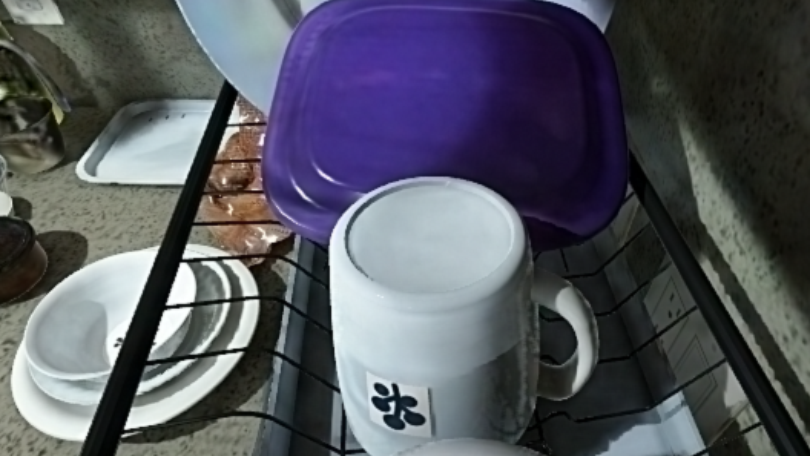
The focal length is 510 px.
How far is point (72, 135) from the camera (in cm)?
81.0
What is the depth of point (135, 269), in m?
0.553
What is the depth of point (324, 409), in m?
0.252
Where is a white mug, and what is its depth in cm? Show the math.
Position in the image: (424, 378)
Opposite edges: (333, 327), (582, 295)
Apparent span = sqrt((582 - 333)^2 + (327 - 295)^2) = 251 px
True span ≈ 9.0 cm
Depth = focal length * true span / apparent span = 510 * 9.0 / 251 = 18.3 cm
